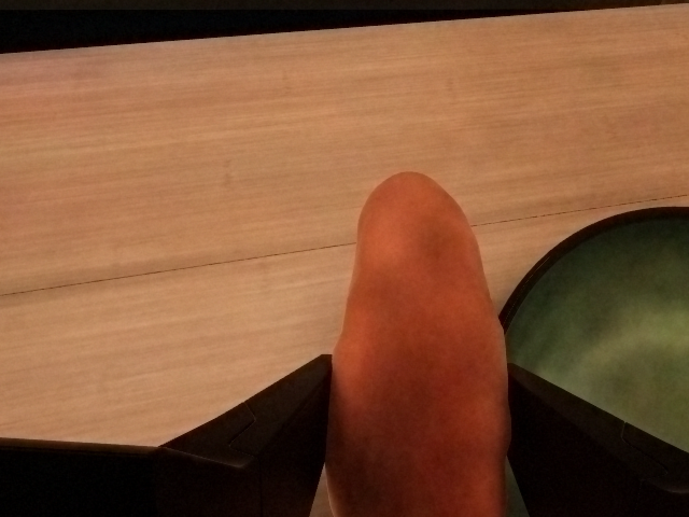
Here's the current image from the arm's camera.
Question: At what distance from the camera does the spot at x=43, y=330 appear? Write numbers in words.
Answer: One hundred eighty-seven millimetres

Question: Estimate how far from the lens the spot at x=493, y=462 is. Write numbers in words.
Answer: Seventy-nine millimetres

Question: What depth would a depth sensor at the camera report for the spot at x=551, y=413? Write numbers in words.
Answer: Seventy-three millimetres

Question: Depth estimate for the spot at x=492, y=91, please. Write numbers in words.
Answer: Two hundred forty-five millimetres

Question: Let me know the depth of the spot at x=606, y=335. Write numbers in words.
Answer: One hundred eighty-three millimetres

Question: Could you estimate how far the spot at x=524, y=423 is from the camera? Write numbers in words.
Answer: Eighty-three millimetres

